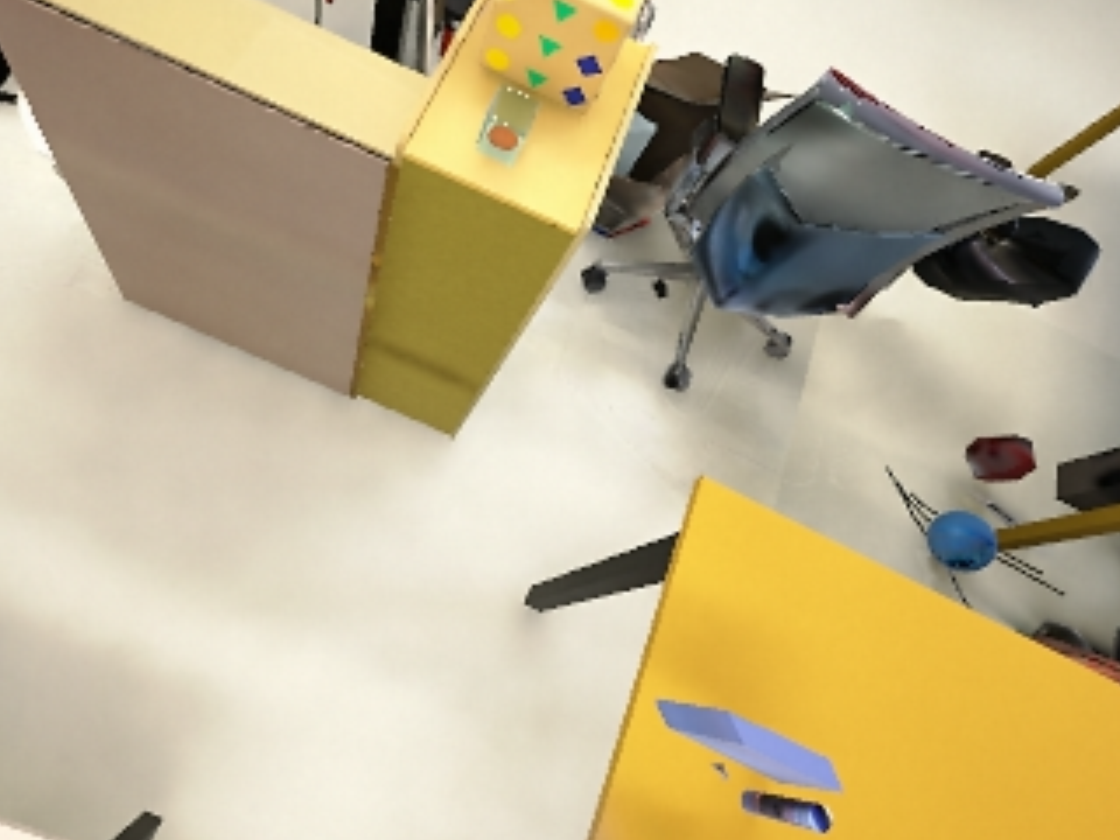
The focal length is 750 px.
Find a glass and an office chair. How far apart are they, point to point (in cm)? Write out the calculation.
Glass: pixel (502, 127), depth ≈ 96.6 cm
Office chair: pixel (838, 176), depth ≈ 142.1 cm
Gap across the image ≈ 65.0 cm
Depth gap = 142.1 - 96.6 = 45.5 cm
Total distance = √(gap across the image² + depth gap²) = √(65.0² + 45.5²) = 79.3 cm
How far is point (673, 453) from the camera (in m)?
2.038
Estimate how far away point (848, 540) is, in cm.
205.2
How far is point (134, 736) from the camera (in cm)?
152.1
